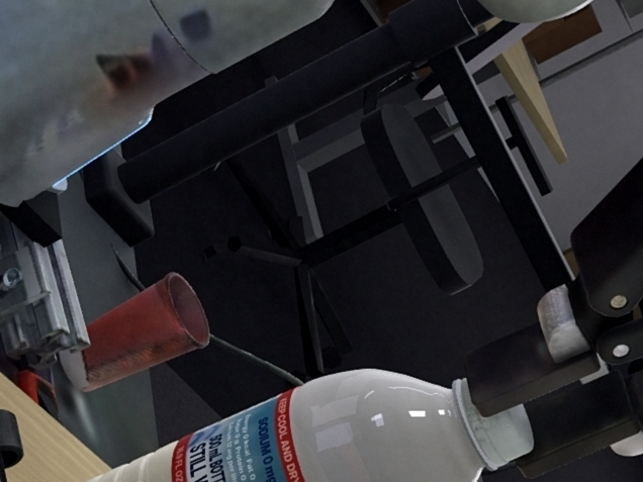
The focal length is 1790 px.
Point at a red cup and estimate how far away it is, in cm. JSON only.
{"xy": [120, 352], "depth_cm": 114.1}
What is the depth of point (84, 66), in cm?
96.9
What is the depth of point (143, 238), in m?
1.36
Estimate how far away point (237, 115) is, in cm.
131.3
